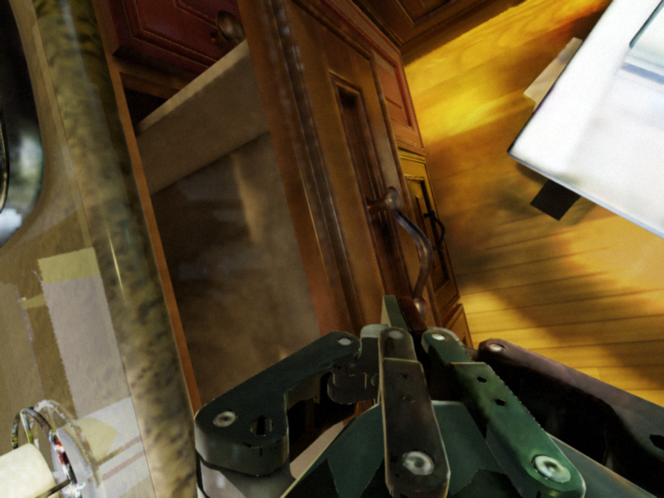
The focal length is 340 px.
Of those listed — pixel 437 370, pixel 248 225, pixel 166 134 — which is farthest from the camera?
pixel 248 225

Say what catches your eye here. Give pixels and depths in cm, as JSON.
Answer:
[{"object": "paper towel holder", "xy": [59, 450], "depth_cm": 23.7}]

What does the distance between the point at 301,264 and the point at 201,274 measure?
15.8 cm

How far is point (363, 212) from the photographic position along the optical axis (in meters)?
0.22

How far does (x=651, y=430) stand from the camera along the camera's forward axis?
0.264 feet

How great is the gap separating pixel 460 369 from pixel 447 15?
0.92m

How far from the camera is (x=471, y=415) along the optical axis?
8.5cm

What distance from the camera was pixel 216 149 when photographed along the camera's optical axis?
0.36 m

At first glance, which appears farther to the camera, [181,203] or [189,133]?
[181,203]

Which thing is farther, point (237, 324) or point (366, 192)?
point (237, 324)

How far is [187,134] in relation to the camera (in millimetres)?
306

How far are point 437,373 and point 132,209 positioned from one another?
18.8 cm

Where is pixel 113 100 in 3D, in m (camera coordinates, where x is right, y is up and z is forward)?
(-0.133, 0.090, 0.207)

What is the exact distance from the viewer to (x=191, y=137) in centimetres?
31.5

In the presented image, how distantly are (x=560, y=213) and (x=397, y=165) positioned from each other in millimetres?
641

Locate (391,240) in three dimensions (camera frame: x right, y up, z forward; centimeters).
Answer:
(4.4, 0.6, 25.0)

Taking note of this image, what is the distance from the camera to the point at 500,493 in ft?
0.22

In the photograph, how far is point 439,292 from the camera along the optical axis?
73.1 centimetres
